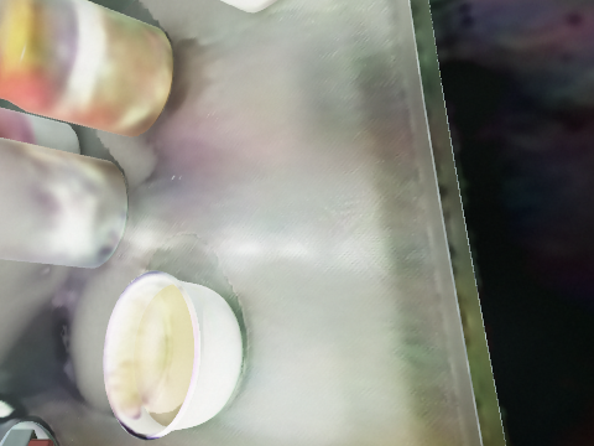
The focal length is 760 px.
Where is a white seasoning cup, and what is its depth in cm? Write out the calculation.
Location: (199, 357)
Edges: (144, 439), (196, 283)
Span in pixels = sqrt((196 - 144)**2 + (439 - 283)**2) = 164 px
Actual span ~ 11.0 cm
Depth = focal length * actual span / span in pixels = 760 * 11.0 / 164 = 51.0 cm
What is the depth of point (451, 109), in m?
0.425
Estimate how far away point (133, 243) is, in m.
0.653
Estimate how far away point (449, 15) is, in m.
0.432
